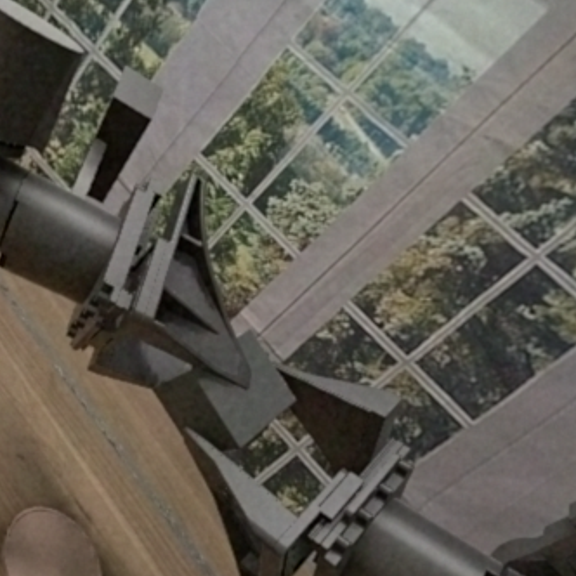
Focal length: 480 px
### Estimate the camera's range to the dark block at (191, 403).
Approx. 10 inches.

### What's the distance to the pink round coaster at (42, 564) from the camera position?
Approx. 12 inches.

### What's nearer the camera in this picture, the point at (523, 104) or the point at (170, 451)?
The point at (170, 451).

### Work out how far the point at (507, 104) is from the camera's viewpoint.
Approx. 30 inches.

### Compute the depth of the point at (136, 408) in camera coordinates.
Approx. 24 inches.

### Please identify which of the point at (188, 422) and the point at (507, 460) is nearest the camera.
The point at (188, 422).

